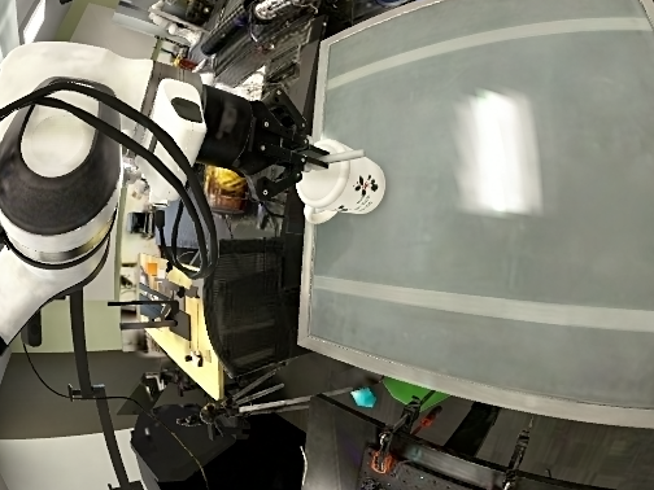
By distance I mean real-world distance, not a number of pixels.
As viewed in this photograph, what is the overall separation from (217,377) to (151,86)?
1581 mm

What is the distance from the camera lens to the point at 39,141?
0.334 ft

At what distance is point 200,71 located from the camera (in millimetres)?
1454

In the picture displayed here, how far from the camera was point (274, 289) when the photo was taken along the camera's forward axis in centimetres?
113.4

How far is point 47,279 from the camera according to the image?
166 millimetres

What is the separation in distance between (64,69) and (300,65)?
1.592 metres

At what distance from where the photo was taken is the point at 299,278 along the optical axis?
1.261 metres

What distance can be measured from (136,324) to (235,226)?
0.917m

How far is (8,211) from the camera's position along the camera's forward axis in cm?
9.4

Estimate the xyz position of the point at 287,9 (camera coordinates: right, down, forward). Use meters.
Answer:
(-0.234, -1.426, 1.430)

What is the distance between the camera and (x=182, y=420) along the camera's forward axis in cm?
104.3

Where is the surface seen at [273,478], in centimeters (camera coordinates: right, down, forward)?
(-32.2, 141.8, 142.4)

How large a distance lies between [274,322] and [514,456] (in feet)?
3.010

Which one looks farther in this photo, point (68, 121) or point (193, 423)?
point (193, 423)

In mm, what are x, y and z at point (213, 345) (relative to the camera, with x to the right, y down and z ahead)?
(-346, 306, 841)

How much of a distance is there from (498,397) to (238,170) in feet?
1.347

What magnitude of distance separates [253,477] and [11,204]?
196.2 cm

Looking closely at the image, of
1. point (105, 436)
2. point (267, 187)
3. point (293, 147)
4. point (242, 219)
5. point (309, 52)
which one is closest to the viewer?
point (267, 187)

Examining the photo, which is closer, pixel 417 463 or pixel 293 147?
pixel 293 147

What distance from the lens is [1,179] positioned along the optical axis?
0.292ft

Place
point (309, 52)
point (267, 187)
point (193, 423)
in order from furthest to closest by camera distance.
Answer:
point (309, 52)
point (193, 423)
point (267, 187)

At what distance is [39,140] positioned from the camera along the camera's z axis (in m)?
0.102

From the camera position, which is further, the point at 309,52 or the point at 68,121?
the point at 309,52
